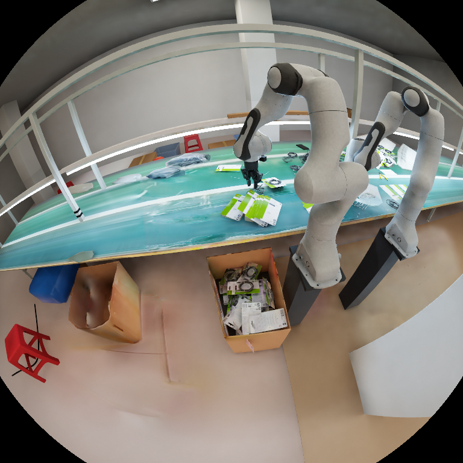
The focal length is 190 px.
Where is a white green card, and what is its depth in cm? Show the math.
Location: (269, 206)
Edges: (260, 205), (278, 214)
Size in the image = √((278 - 260)² + (214 - 205)²) = 20 px
Physical size ≈ 10.0 cm
Depth = focal length × physical size / size in the image = 190 × 10.0 / 20 = 95.0 cm
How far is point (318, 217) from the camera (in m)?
0.53
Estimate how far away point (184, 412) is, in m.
0.78
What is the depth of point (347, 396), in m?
0.70
